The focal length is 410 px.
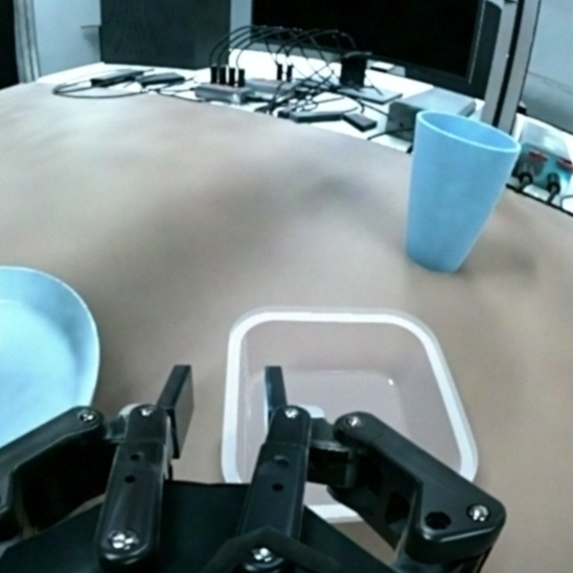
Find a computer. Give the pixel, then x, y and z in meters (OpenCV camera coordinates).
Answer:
[136, 13], at (-0.406, -0.769, 0.902)

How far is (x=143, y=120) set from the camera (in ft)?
1.839

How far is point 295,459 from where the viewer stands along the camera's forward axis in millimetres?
89

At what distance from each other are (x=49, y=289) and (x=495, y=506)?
9.77 inches

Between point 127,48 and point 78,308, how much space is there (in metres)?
1.113

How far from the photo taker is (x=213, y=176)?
0.410m

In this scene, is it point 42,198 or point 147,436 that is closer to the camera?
point 147,436

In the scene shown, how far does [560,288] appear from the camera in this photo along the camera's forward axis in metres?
0.312

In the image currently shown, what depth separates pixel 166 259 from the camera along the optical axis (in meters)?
0.291

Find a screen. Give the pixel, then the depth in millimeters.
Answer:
(427, 41), 680 millimeters

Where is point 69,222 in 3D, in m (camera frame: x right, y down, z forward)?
(-0.192, -0.058, 0.322)

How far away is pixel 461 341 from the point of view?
0.824 feet

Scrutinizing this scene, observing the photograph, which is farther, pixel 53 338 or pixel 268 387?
pixel 53 338

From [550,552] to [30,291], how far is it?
1.090 feet

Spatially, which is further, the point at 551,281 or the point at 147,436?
the point at 551,281

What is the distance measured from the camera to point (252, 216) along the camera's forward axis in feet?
1.144

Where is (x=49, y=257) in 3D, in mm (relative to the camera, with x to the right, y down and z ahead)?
(-185, -23, 280)

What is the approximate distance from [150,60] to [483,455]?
1.174 metres

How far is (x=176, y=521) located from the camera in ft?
0.243

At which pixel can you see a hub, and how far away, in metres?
[207,91], 0.655 metres

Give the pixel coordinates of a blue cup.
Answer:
[442, 161]
